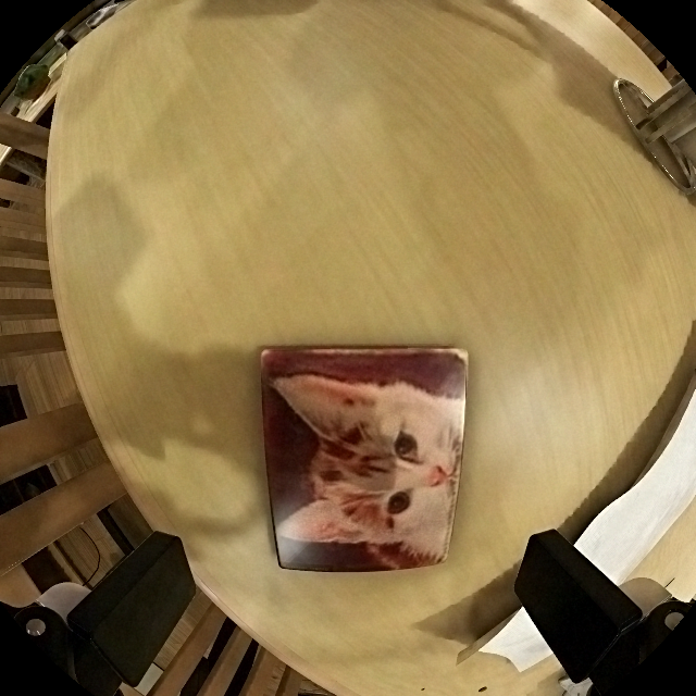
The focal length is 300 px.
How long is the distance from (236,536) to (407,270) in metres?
0.14

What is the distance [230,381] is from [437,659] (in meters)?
0.23

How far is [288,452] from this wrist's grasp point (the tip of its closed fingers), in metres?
0.05

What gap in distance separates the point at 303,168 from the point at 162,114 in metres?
0.10

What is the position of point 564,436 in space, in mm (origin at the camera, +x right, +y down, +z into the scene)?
(104, 42, 111)

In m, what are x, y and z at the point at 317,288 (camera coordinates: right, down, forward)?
(-0.012, -0.022, 0.111)

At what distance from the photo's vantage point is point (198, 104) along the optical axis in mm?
109

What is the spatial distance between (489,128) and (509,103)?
32mm

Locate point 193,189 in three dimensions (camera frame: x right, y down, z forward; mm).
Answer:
(-71, -73, 110)

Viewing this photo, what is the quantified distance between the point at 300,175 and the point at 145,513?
183mm

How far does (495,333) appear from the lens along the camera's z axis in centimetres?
11.0

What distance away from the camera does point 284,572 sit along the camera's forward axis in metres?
0.11

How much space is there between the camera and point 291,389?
0.10m

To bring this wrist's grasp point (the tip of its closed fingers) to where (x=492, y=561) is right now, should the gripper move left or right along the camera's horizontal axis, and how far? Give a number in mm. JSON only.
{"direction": "right", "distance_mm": 72}

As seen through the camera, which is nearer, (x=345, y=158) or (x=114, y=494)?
(x=345, y=158)

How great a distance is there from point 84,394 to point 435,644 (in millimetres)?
254

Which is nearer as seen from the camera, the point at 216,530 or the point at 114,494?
the point at 216,530

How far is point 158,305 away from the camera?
0.11 meters

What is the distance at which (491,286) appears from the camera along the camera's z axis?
0.361 ft

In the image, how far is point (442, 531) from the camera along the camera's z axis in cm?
10.5

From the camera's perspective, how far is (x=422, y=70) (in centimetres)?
10.8

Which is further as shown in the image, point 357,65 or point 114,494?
point 114,494

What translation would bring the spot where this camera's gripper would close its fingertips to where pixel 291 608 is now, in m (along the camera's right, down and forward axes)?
(-0.032, 0.083, 0.046)

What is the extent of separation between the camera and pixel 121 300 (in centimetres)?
11.1

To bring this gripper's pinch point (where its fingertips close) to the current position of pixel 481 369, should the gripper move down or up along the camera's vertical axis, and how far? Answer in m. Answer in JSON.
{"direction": "up", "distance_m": 0.048}
